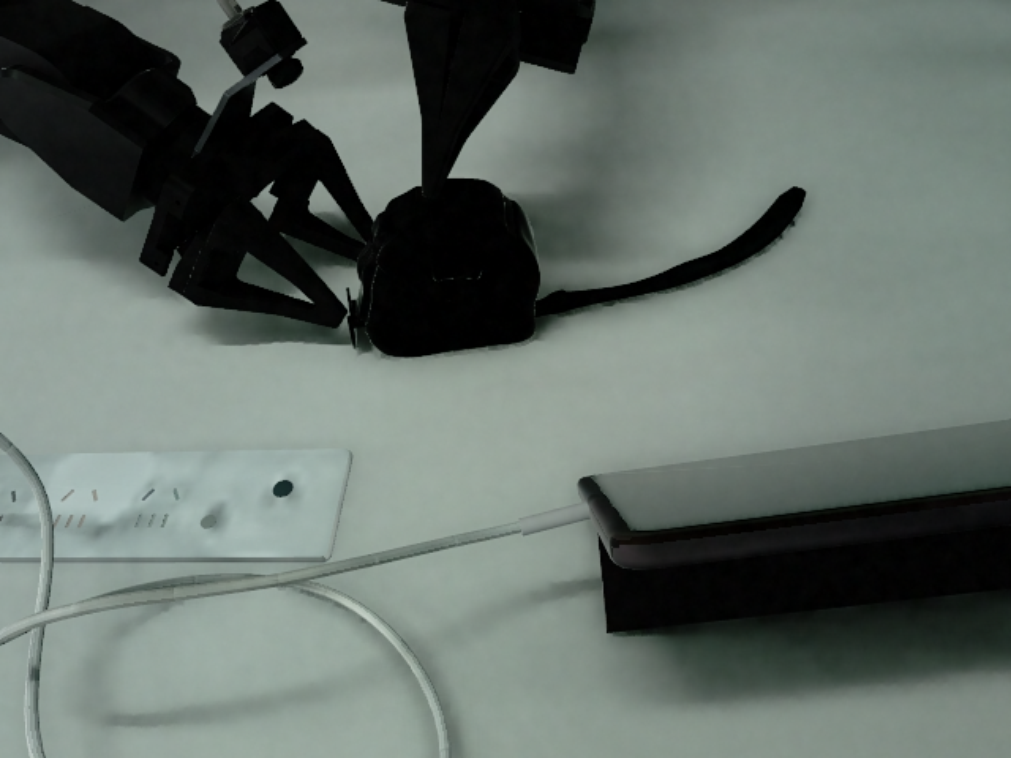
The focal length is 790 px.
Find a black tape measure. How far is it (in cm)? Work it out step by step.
Position in the image: (481, 258)
Edge pixels: (358, 278), (536, 253)
Size in the image = sqrt((536 - 358)^2 + (278 - 253)^2) = 180 px
Actual size: about 8.9 cm
Depth = focal length * actual size / size in the image = 790 * 8.9 / 180 = 39.1 cm
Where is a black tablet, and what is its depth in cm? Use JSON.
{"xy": [891, 532], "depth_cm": 20.2}
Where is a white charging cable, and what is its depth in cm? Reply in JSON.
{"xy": [67, 611], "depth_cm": 23.5}
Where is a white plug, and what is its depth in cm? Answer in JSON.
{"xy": [559, 520], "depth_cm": 28.0}
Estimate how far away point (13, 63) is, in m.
0.380
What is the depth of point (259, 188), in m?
0.415
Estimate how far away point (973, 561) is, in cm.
29.7
